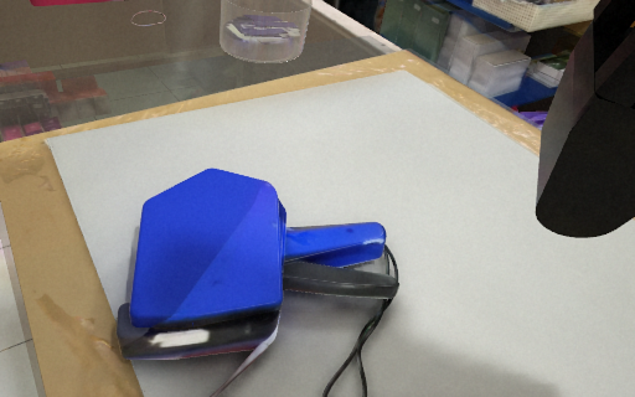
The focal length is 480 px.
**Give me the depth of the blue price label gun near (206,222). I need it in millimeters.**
about 351 millimeters

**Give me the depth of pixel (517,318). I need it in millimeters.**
about 372 millimeters

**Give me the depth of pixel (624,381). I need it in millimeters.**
about 340 millimeters

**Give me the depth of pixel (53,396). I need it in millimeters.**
about 287 millimeters

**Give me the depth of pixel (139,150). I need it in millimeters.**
about 480 millimeters

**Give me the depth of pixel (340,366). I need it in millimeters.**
about 322 millimeters

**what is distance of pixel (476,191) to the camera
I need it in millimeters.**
about 495 millimeters

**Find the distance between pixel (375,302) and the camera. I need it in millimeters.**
about 368 millimeters

